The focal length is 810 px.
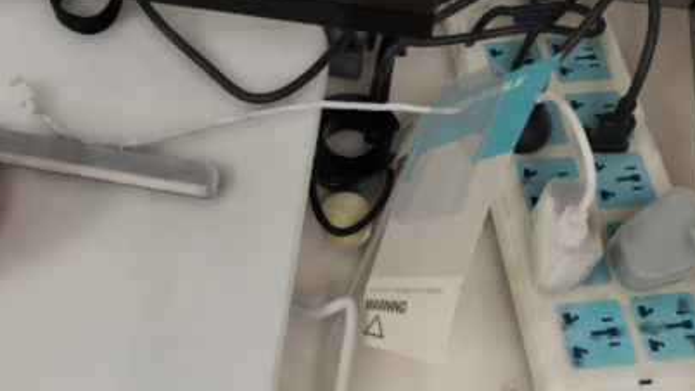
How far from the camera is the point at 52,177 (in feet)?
1.384

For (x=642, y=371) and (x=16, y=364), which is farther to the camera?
(x=642, y=371)

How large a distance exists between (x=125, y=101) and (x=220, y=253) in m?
0.110

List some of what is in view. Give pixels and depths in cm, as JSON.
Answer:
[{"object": "grey plug", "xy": [676, 222], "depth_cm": 43.0}, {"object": "charger", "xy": [555, 239], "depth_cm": 40.4}]

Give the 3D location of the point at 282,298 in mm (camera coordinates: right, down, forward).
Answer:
(-32, 50, 395)

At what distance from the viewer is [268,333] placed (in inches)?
15.18

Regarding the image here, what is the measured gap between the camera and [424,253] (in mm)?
404

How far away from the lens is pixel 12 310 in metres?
0.385

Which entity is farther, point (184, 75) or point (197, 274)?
point (184, 75)

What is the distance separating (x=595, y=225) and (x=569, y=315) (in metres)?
0.052

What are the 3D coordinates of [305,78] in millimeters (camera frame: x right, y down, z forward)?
(-24, -65, 453)

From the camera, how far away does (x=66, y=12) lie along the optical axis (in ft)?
1.513

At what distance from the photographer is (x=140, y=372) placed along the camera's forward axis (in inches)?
14.68

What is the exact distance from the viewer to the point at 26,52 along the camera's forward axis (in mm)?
462

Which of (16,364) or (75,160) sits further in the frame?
(75,160)

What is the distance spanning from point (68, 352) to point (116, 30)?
0.196 metres

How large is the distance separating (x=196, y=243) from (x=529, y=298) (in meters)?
0.176

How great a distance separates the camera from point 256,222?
414mm
